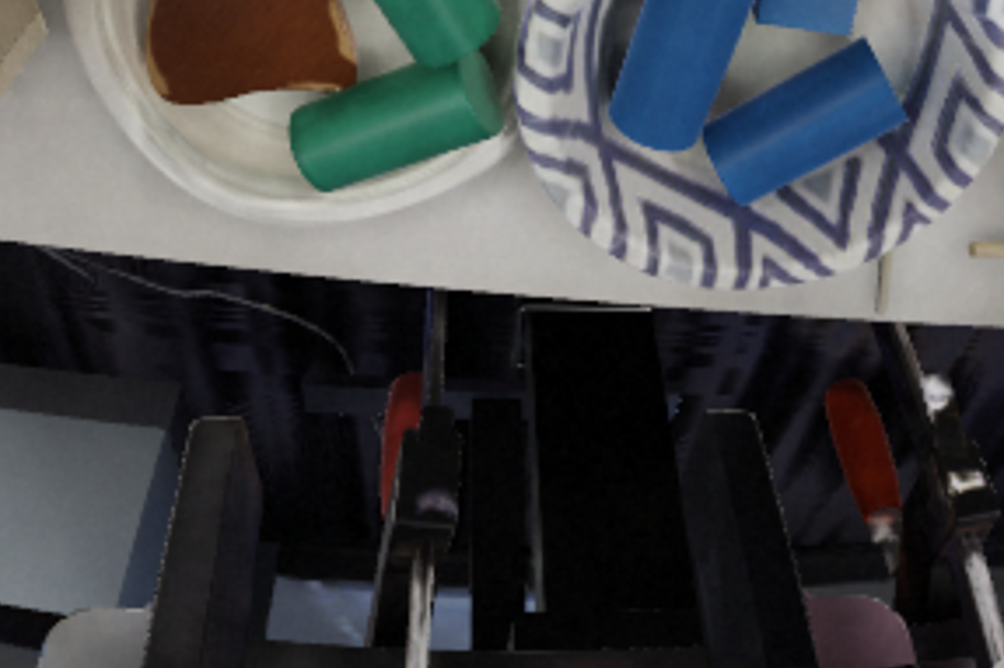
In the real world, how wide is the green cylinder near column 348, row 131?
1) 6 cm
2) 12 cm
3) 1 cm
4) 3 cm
4
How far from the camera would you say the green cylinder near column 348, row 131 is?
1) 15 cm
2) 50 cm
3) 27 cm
3
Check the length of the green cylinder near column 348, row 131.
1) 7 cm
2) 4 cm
1
